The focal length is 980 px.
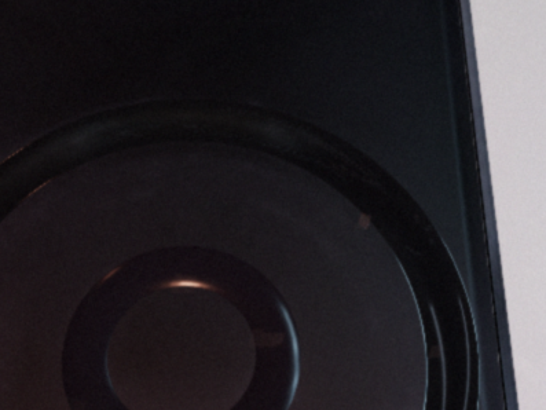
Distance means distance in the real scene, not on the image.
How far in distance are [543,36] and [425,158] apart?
16.0cm

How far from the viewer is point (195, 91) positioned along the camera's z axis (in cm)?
11.5

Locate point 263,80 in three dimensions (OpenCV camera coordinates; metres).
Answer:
(-0.001, -0.014, 0.115)

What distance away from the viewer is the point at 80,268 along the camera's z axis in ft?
0.345

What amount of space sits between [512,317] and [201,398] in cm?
14.2

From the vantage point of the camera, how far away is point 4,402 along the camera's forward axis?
99mm

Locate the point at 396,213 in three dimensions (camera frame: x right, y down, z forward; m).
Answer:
(0.014, 0.001, 0.108)

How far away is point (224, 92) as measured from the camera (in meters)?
0.115

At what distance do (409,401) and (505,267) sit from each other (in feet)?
0.454

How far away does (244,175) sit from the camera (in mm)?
110

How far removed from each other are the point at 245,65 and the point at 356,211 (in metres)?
0.023

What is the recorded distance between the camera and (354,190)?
10.9cm

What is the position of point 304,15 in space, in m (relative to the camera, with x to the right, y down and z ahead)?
(0.004, -0.023, 0.119)

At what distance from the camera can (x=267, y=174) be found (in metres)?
0.110

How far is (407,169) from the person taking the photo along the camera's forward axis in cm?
11.0

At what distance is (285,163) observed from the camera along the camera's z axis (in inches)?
4.36

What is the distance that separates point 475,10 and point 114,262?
179mm
